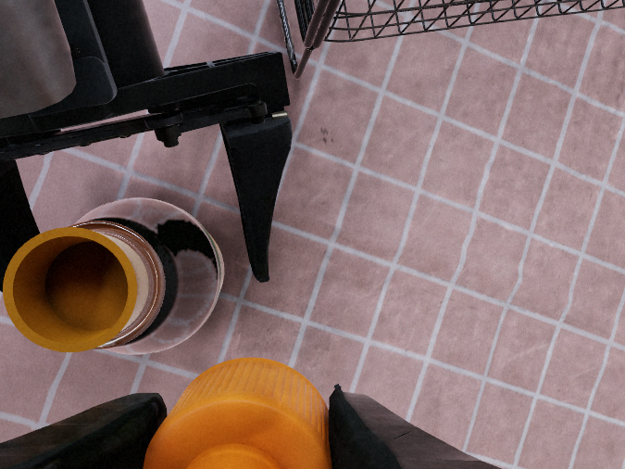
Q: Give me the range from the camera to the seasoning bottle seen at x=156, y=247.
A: ~116 millimeters
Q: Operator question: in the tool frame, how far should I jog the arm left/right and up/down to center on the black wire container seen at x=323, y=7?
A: 18 millimeters right; 127 millimeters up
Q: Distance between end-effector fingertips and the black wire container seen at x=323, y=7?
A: ~161 millimeters
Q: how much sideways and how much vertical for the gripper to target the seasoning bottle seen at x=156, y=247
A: 29 millimeters left; 35 millimeters up
